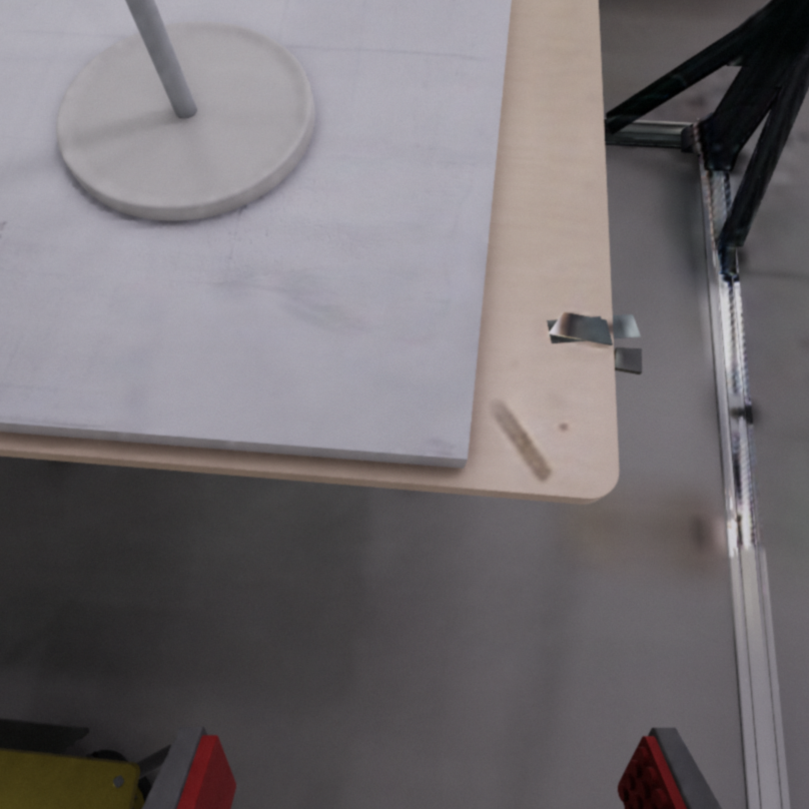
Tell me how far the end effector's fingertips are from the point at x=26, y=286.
0.424 m

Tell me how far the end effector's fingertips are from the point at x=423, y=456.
0.221 m

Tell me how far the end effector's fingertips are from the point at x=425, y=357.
0.269 m

